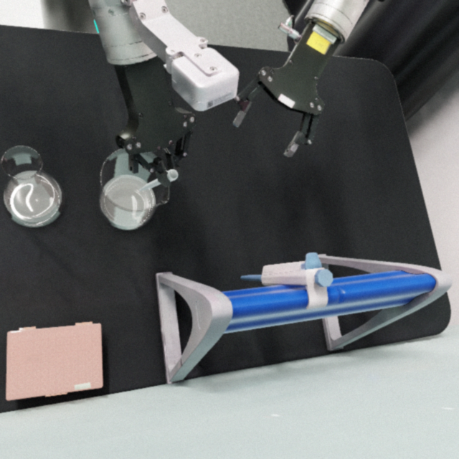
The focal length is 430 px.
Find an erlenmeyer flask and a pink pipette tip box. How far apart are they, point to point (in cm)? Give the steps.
Erlenmeyer flask: pixel (41, 208), depth ≈ 59.0 cm
Pink pipette tip box: pixel (33, 368), depth ≈ 54.0 cm
Offset across the image ≈ 20.5 cm
Depth offset = 59.0 − 54.0 = 5.0 cm
Distance = √(offset across the image² + depth offset²) = √(20.5² + 5.0²) = 21.1 cm
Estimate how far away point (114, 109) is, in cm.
72.1
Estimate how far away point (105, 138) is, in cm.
70.4
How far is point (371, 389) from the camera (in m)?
0.36
